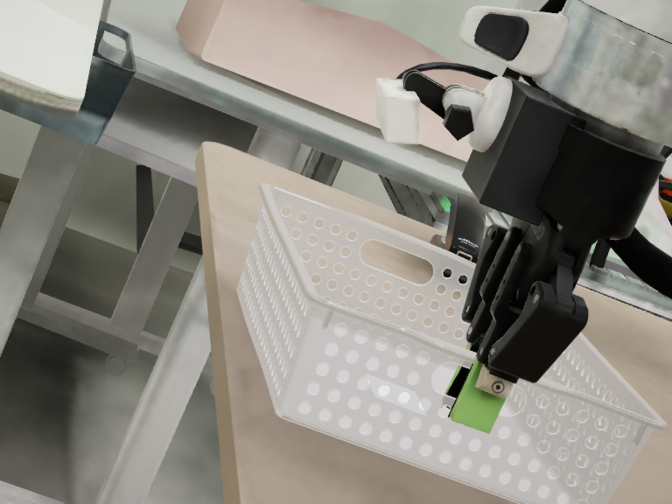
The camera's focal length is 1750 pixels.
How distant is the surface at (290,489) from the white basket at (395,380)? [centimetres]
Answer: Looks like 8.5 cm.
How distant is the surface at (297,178) from the surface at (402,104)? [centimetres]
Answer: Looks like 74.7 cm.
How distant is the surface at (429,221) from the surface at (509,268)? [centimetres]
Answer: Looks like 161.6 cm.
How distant is the surface at (607,122) from the surface at (636,281)? [centimetres]
Answer: Looks like 174.2 cm.
